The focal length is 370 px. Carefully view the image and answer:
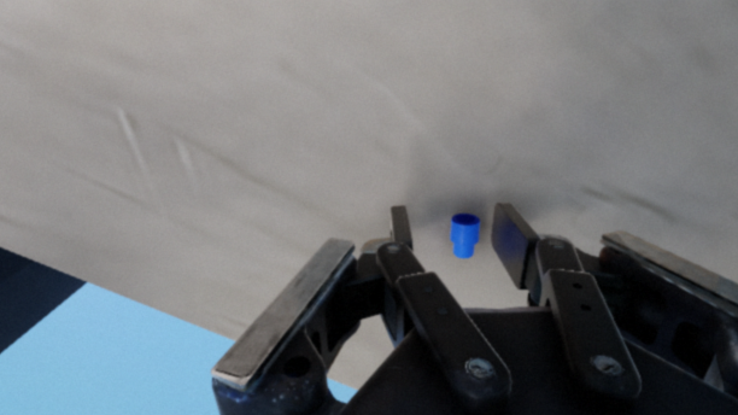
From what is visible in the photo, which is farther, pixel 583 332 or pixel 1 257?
pixel 1 257

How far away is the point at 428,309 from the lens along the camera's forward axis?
8.9cm

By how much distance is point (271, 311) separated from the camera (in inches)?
3.63

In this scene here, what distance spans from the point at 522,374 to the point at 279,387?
0.169ft

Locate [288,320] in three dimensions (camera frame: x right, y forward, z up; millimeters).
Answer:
(-19, 89, -27)

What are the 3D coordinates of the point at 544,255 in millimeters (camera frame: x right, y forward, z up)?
(56, 118, -15)

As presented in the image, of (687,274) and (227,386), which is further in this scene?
(687,274)

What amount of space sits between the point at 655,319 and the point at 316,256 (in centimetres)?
10.6

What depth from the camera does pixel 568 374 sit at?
76 millimetres

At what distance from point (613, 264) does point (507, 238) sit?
0.138ft

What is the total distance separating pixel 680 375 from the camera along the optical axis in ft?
0.25

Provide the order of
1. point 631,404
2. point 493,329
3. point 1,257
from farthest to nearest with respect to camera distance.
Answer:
point 1,257 → point 493,329 → point 631,404

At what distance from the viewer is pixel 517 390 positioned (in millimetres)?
75

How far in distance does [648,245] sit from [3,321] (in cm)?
49.9

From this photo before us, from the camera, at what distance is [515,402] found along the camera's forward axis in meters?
0.07

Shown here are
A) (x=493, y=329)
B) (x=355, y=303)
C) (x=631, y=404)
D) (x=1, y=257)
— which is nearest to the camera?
(x=631, y=404)

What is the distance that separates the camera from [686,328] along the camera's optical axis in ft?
0.34

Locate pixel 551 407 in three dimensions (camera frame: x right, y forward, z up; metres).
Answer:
(0.036, 0.071, -0.039)

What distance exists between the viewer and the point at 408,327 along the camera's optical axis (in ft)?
0.34

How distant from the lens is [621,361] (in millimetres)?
73

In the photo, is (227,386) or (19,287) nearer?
(227,386)

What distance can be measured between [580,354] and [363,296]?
6.4 cm

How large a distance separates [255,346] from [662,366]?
0.09 meters
